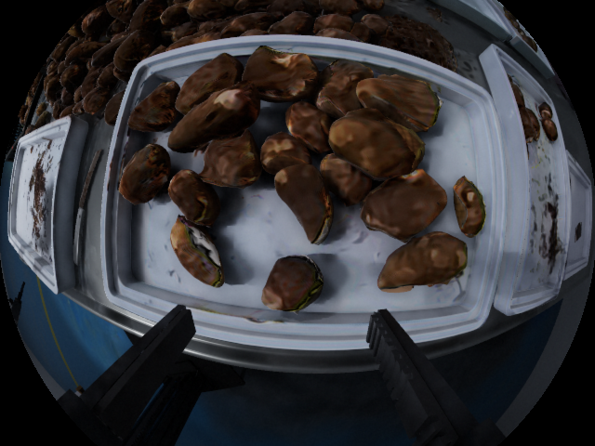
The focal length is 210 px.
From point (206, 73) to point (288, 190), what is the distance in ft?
0.45

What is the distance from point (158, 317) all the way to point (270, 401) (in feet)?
4.75

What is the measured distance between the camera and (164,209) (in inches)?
7.33

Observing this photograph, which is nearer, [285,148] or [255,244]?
[285,148]

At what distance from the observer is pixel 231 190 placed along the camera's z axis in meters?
0.18

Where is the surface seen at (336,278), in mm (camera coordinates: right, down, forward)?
(36, 52, 186)

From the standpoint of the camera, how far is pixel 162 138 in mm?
185

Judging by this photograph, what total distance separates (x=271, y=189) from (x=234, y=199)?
0.04m

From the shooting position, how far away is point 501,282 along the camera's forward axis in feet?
0.60

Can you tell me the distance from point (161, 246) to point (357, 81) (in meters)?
0.25

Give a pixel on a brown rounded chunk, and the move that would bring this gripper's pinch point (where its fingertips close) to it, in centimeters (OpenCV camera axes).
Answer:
(301, 271), offset (1.0, -0.1, 8.7)

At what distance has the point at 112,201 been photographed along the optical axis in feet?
0.53

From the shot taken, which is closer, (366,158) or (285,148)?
(366,158)

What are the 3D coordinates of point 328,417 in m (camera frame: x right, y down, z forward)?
(0.235, 1.471, 1.054)

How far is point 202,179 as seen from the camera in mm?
158

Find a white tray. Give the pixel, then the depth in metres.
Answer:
(65, 254), 0.182 metres

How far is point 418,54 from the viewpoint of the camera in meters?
0.18

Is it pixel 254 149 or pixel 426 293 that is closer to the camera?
pixel 254 149

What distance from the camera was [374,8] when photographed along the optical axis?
17.0cm
